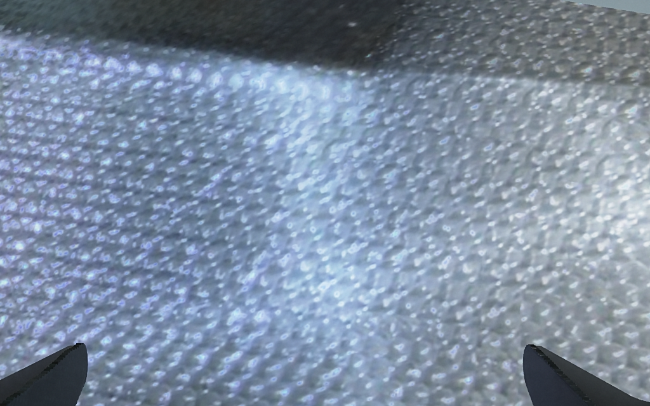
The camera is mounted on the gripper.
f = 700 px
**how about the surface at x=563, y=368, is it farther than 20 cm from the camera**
no

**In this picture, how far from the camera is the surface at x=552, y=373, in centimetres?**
The surface at x=552, y=373 sits about 11.5 cm away.

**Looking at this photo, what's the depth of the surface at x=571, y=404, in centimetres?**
About 10.6 cm.

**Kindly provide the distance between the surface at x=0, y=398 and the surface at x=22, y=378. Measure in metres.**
approx 0.009 m

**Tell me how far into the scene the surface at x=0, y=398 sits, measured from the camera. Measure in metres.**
0.102 m, roughly.

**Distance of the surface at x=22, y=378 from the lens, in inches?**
That's 4.4 in.

